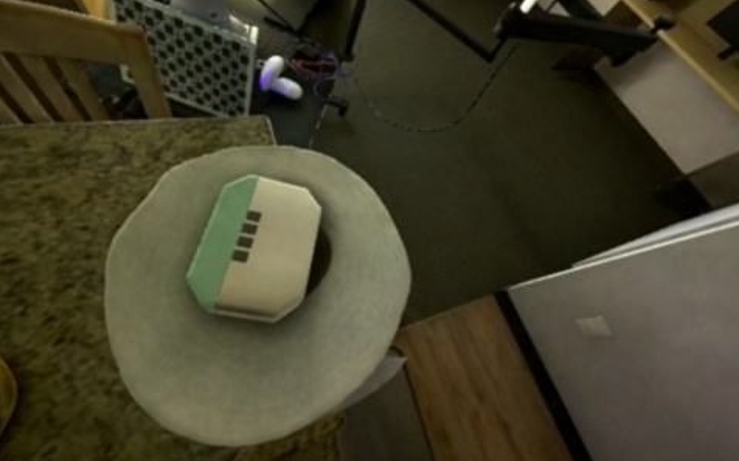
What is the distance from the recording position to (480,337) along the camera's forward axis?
1.570m

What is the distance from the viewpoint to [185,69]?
0.608 meters

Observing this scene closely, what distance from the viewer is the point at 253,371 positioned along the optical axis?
119 millimetres

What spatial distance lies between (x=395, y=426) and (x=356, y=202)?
0.675 m

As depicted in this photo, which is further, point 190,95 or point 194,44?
point 190,95

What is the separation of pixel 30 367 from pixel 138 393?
33.8 cm

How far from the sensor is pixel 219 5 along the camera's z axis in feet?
1.787

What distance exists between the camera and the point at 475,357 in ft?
4.988

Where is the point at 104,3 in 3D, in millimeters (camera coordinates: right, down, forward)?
(-1104, -945, 1063)

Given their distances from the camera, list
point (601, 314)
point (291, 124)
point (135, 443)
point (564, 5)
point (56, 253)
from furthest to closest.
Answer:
point (601, 314) > point (291, 124) > point (564, 5) > point (56, 253) > point (135, 443)

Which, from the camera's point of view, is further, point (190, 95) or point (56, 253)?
point (190, 95)

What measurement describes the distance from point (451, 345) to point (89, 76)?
167.0 centimetres

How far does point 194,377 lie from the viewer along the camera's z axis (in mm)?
111

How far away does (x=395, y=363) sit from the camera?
5.84 inches

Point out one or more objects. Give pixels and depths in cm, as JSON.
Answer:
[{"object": "wooden chair", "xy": [64, 30], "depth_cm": 37.3}]

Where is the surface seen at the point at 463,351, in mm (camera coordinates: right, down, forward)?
(456, 588, 1511)

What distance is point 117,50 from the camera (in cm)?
40.4

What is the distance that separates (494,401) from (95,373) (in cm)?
159.1
